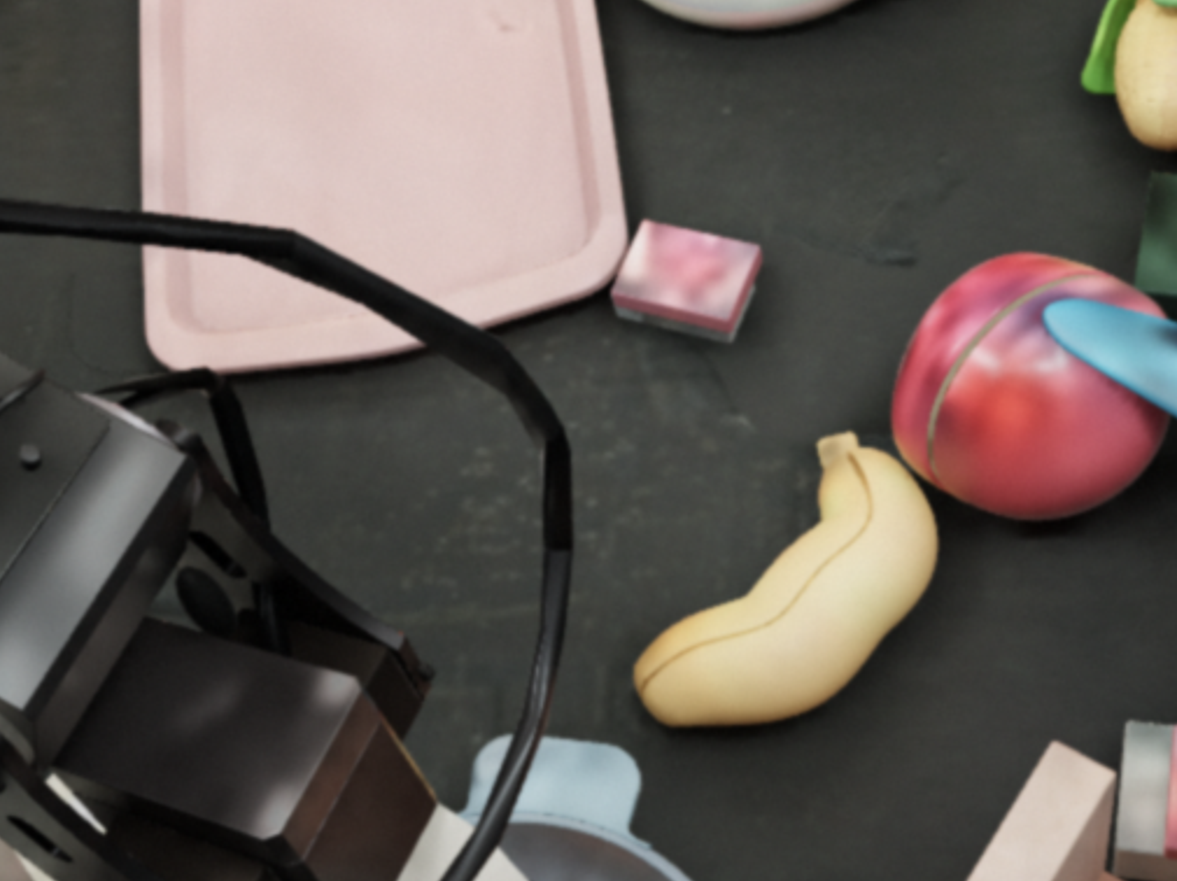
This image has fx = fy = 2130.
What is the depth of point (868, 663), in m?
0.547
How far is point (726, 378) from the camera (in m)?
0.599
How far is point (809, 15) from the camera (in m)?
0.640
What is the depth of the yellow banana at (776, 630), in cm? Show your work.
Real span ≈ 8.3 cm
Endpoints: (699, 724), (908, 472)
Apparent span = √((908 − 699)² + (724 − 472)²) = 327 px
Depth = focal length × real span / apparent span = 2130 × 8.3 / 327 = 54.1 cm
